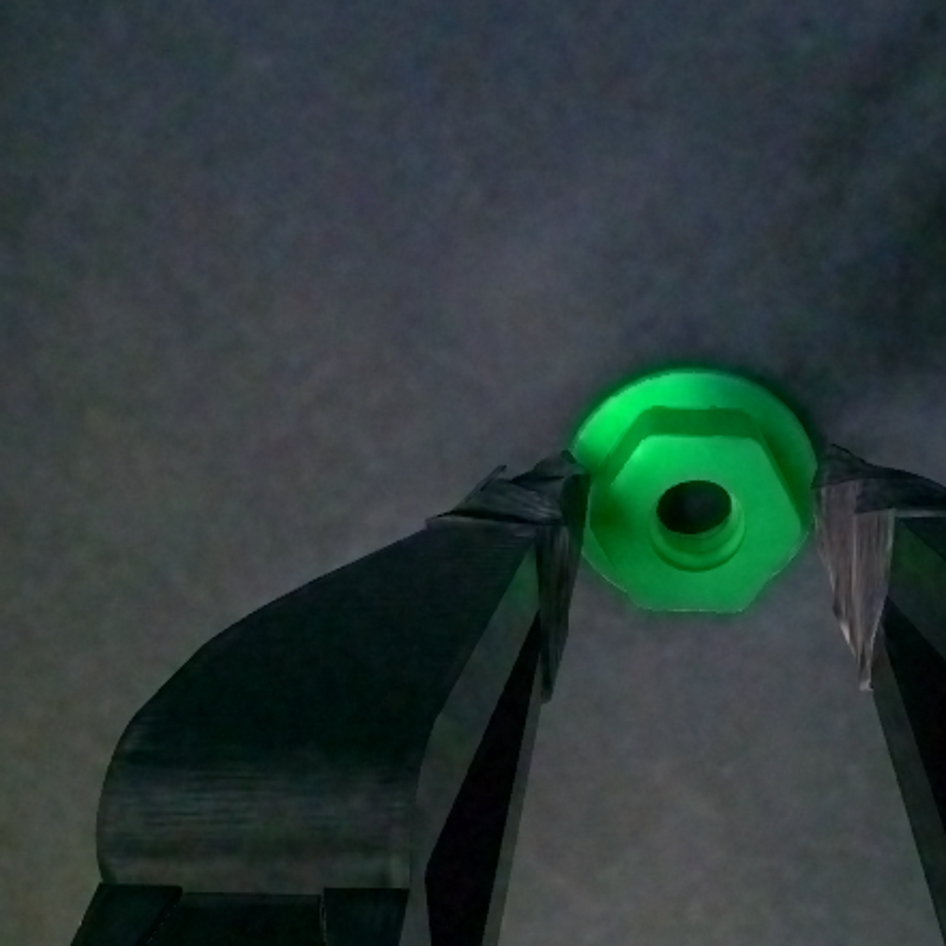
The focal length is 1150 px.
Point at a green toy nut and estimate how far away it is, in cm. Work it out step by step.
Location: (723, 449)
Edge pixels: (692, 366), (692, 610)
Apparent span = 610 - 366 = 244 px
Real span: about 3.1 cm
Distance from the camera = focal length * real span / apparent span = 1150 * 3.1 / 244 = 14.6 cm
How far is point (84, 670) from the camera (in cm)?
16.6
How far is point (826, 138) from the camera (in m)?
0.14
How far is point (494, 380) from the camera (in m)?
0.15
